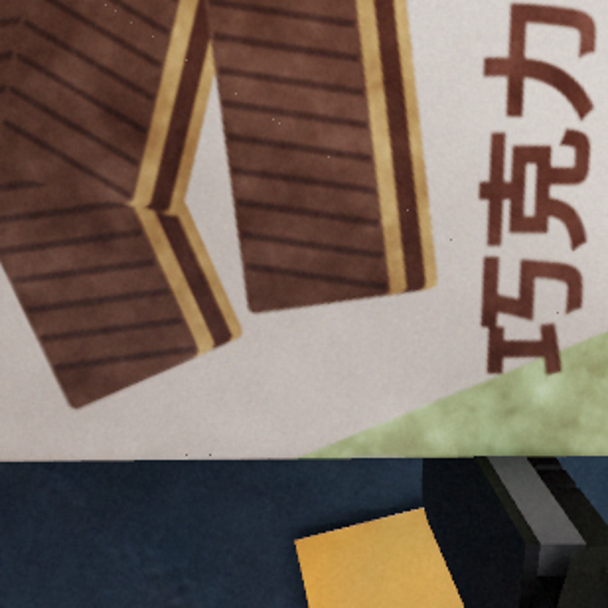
Question: Where along the depth axis is the point at (255,293), counting from the camera? Reply in plain English.
Answer: The z-distance from the camera to the point at (255,293) is 9.9 centimetres.

Question: In three-dimensional space, how far apart are the point at (348,567) and the point at (16,289)? Reply in plain English.
Answer: A straight line from the point at (348,567) to the point at (16,289) would be 14.7 centimetres long.

Question: I'd like the distance from the camera to the point at (380,389). Reply in plain English.
Answer: The point at (380,389) sits 10.5 centimetres from the camera.

Question: The point at (160,304) and the point at (348,567): which of them is farther from the lens? Reply in plain English.
Answer: Between the point at (160,304) and the point at (348,567), the greater distance from the camera belongs to the point at (348,567).

Question: I'd like to know the distance between the point at (160,304) and the point at (528,409). Reply in plain English.
Answer: The real-world distance between the point at (160,304) and the point at (528,409) is approximately 4.9 centimetres.

